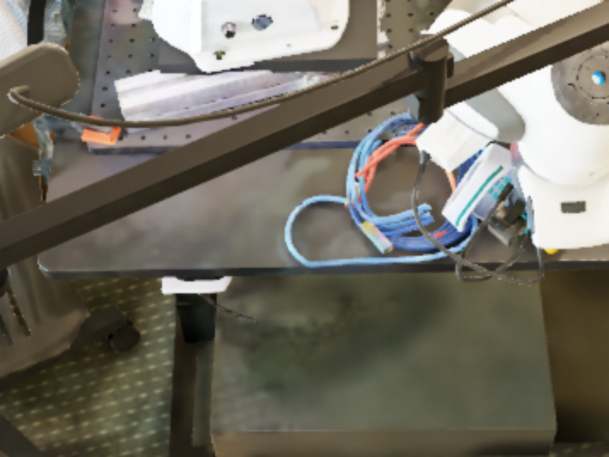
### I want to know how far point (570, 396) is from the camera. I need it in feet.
About 6.1 ft.

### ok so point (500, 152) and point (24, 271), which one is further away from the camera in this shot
Point (24, 271).

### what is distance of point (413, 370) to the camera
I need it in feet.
About 5.9 ft.

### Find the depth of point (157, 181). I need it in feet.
About 2.2 ft.

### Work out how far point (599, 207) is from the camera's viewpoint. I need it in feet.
About 3.4 ft.

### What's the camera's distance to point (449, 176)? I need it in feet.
About 4.4 ft.

